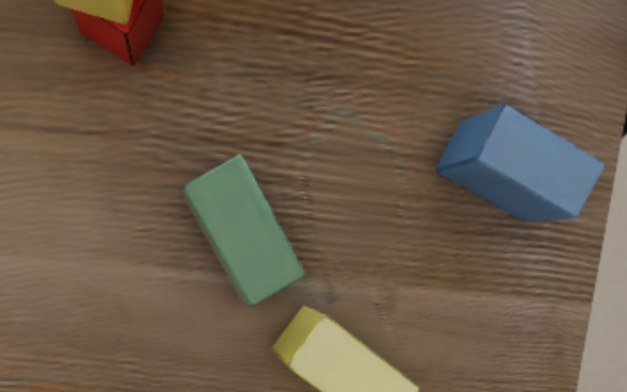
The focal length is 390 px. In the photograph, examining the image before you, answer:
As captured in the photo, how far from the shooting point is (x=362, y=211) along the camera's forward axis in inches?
8.72

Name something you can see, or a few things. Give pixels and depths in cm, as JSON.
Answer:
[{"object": "red cube", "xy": [135, 43], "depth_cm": 17.5}, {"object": "blue block", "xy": [530, 188], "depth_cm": 22.0}, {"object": "long green block", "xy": [250, 266], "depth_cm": 16.7}]

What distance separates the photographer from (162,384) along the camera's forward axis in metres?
0.172

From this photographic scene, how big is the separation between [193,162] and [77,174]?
0.186 ft

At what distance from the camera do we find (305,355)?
171mm

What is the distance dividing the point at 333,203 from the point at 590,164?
0.117 m

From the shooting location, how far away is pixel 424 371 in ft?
0.734

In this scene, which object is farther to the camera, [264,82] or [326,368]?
[264,82]

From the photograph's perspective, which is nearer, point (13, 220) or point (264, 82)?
point (13, 220)

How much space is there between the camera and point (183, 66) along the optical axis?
0.198 m

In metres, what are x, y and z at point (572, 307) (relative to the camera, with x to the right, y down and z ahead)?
(0.139, 0.069, 0.260)

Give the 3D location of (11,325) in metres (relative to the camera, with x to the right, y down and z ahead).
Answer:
(-0.144, 0.060, 0.150)

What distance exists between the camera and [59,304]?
0.523ft

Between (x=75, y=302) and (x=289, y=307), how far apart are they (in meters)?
0.109

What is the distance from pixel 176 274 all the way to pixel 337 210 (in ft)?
0.294

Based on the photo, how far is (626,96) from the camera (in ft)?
0.933

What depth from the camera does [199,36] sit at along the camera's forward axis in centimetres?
20.2
